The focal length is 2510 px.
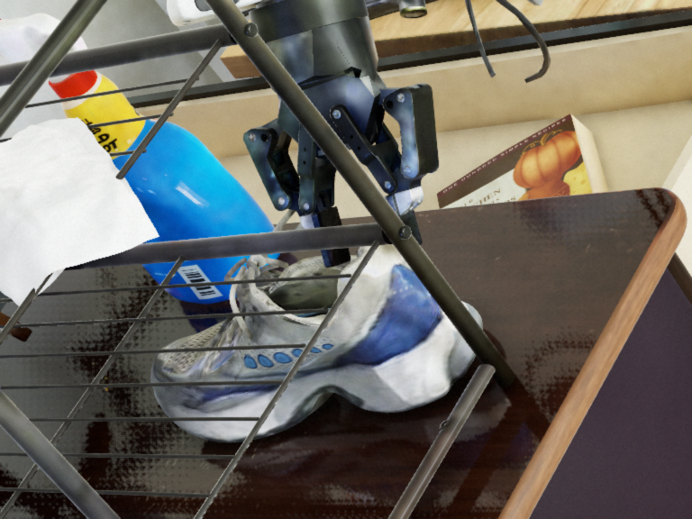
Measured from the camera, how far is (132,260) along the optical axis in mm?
1760

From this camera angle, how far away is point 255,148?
1682 millimetres

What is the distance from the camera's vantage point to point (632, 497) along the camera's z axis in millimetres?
1683

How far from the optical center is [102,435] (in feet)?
6.22

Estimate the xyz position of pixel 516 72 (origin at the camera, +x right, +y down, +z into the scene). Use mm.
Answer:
(143, -157, 2099)

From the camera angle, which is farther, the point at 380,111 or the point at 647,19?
the point at 647,19

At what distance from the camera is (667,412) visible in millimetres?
1715

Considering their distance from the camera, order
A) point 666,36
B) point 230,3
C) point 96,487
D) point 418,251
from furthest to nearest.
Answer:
point 666,36 > point 96,487 > point 418,251 > point 230,3

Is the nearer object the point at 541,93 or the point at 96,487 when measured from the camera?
the point at 96,487

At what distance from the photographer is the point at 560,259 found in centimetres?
172.5

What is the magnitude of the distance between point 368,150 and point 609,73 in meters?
0.47

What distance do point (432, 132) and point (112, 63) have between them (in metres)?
0.21

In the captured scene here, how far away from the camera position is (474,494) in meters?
1.58

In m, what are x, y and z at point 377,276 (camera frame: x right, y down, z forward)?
(0.020, 0.011, 1.645)

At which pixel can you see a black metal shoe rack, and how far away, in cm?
[286,87], 151.3 cm

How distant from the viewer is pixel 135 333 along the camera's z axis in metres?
1.98

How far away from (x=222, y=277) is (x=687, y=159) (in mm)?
363

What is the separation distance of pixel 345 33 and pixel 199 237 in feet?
1.03
